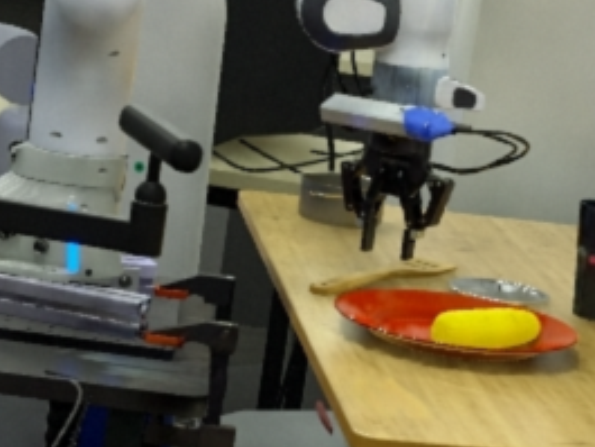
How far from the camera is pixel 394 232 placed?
2899 mm

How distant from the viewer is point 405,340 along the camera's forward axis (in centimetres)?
220.7

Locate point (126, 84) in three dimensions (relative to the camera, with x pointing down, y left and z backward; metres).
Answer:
(-0.158, 0.194, -2.507)

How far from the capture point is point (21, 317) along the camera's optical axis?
2.480 metres

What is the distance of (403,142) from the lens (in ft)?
8.238

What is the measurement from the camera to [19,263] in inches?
98.58

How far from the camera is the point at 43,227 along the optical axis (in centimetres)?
203.1

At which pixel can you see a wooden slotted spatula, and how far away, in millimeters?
(414,270), 2605 millimeters

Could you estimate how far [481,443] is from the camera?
6.287 feet

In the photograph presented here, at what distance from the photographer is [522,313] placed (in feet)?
7.510

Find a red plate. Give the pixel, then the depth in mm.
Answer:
(396,320), 2350 mm

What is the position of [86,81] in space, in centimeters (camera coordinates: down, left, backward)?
(-15.9, 23.7, -247.4)
